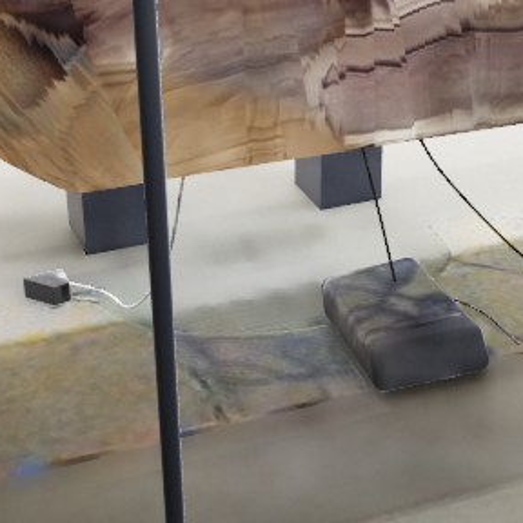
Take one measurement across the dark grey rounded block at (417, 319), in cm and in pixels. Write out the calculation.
Physical span ≈ 21.5 cm
Edge pixels: (341, 339), (462, 308)
Span in the image = √((462 − 341)² + (339 − 308)²) = 125 px
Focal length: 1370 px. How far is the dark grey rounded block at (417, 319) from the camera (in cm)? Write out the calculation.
Depth = focal length × physical span ÷ span in the image = 1370 × 21.5 ÷ 125 = 235.6 cm
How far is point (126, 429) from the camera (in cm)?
218.6
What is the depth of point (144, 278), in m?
2.609
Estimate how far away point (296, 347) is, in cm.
239.6
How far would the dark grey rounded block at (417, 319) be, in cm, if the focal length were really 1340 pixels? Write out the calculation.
Depth = focal length × physical span ÷ span in the image = 1340 × 21.5 ÷ 125 = 230.5 cm
